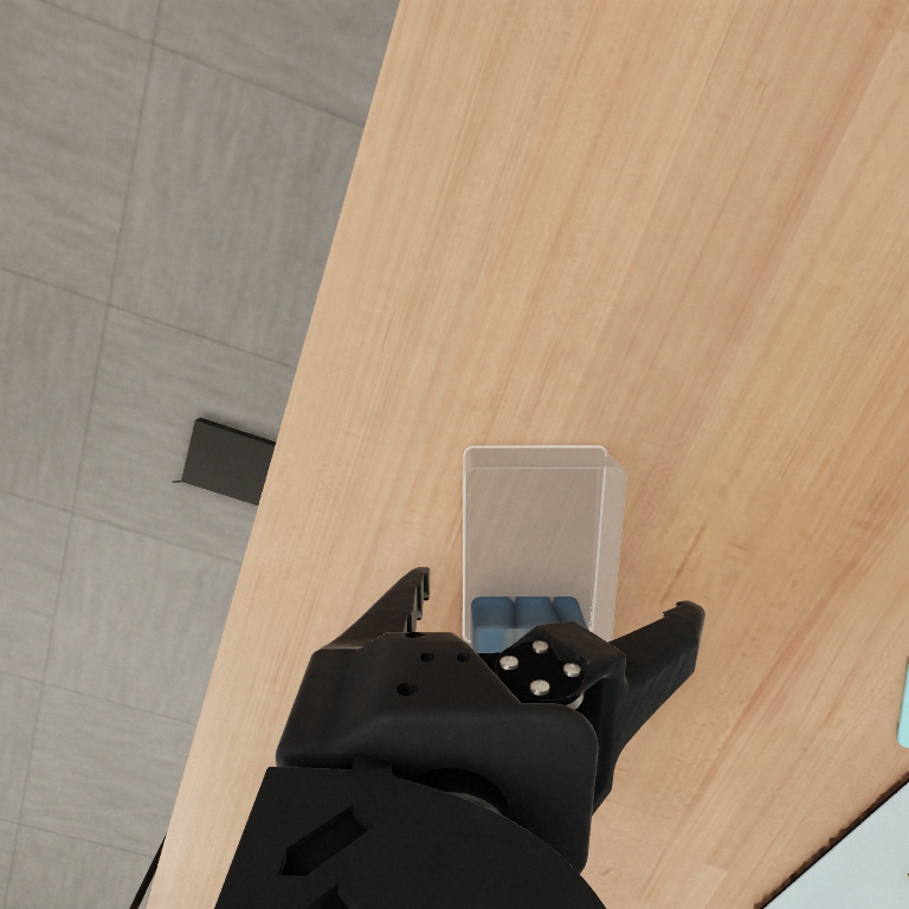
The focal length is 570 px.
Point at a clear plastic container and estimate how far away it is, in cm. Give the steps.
Pixel: (515, 508)
Edges: (463, 545), (619, 545)
Apparent size = 619 - 463 = 156 px
True size ~ 6.1 cm
Distance from the camera = focal length * true size / apparent size = 570 * 6.1 / 156 = 22.3 cm
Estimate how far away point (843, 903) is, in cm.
28.5
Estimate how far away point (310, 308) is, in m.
0.933
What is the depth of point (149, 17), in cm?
81.5
